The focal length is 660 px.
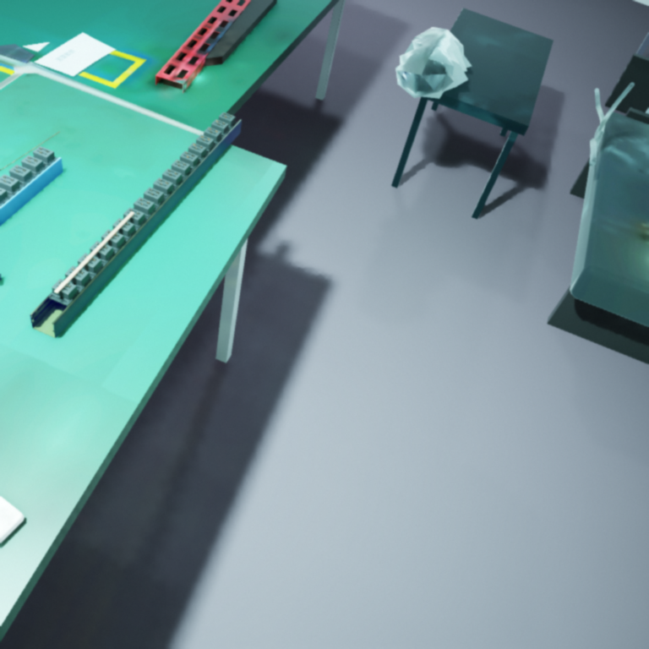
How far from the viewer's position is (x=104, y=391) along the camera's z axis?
1.236 meters

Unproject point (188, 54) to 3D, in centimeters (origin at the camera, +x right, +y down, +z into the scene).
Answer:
(-41.6, -82.7, 201.5)

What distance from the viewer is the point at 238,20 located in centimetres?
222.5

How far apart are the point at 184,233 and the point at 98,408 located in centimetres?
50.9

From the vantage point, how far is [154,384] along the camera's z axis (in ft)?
4.230

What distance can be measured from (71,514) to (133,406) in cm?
22.3

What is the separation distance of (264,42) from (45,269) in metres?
1.234

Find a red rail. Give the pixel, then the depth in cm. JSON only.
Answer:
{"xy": [190, 68], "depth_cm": 196.4}

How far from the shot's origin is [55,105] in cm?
177.3

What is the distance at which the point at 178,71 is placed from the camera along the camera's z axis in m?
1.943

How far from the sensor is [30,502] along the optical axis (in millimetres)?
1076

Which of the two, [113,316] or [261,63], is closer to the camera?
[113,316]

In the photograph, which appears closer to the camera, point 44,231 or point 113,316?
point 113,316

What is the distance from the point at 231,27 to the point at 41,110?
75.0 centimetres

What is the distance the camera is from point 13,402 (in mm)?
1185

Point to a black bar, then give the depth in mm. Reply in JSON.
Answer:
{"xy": [238, 35], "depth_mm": 2160}

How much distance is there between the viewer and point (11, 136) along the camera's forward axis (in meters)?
1.655

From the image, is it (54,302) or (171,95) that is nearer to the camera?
(54,302)

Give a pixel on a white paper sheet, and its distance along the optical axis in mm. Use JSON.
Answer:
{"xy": [63, 58], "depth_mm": 1918}

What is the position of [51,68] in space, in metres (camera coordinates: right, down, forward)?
(-0.777, -0.732, 1.876)
